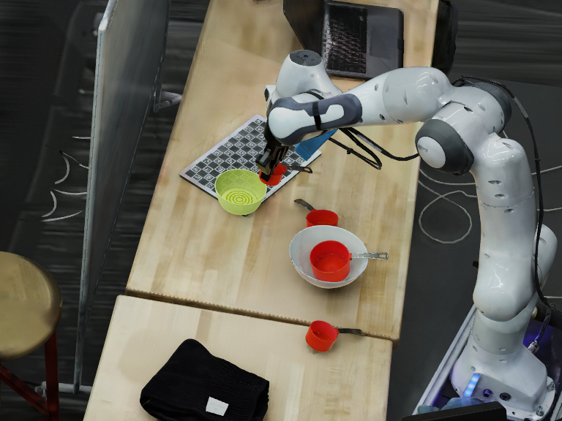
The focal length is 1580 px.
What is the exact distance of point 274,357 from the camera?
130.10 inches

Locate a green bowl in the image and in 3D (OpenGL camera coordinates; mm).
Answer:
[243,198], at (-86, 28, -3617)

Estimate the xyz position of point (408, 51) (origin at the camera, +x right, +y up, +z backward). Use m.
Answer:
(0.333, 0.414, -4.110)

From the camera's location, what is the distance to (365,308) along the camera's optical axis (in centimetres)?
343.6

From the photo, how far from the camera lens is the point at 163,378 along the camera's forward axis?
316.3cm

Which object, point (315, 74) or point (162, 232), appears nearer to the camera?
point (315, 74)

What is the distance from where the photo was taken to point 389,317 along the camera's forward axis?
3424 mm

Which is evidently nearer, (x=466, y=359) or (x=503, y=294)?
(x=503, y=294)

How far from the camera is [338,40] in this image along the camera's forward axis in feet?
13.392

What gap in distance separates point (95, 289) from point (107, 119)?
0.624 m

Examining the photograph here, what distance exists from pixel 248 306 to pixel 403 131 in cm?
72.6

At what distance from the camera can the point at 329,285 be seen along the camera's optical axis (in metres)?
3.386

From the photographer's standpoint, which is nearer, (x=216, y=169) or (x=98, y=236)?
(x=216, y=169)

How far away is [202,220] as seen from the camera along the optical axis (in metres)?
3.572

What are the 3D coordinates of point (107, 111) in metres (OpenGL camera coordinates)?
(-0.407, 0.232, -3.693)

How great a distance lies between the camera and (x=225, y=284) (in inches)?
135.36

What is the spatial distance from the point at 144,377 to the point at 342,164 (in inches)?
32.33

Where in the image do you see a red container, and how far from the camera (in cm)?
[282, 169], 355.7 cm

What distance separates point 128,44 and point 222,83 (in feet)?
0.821
